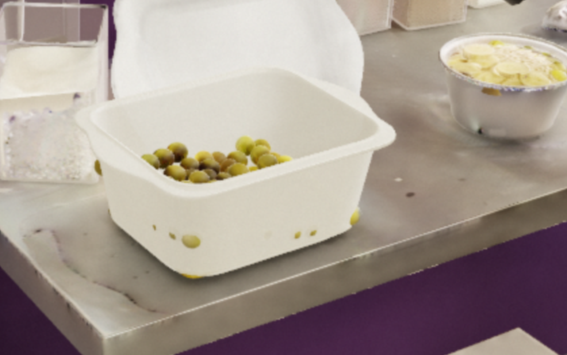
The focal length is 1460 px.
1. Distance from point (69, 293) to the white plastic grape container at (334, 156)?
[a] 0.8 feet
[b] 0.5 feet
a
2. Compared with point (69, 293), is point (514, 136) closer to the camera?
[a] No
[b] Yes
a
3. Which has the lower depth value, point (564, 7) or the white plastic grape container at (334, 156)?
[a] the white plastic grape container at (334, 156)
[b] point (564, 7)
a
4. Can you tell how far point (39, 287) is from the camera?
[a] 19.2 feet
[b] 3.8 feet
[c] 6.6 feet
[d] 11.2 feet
b
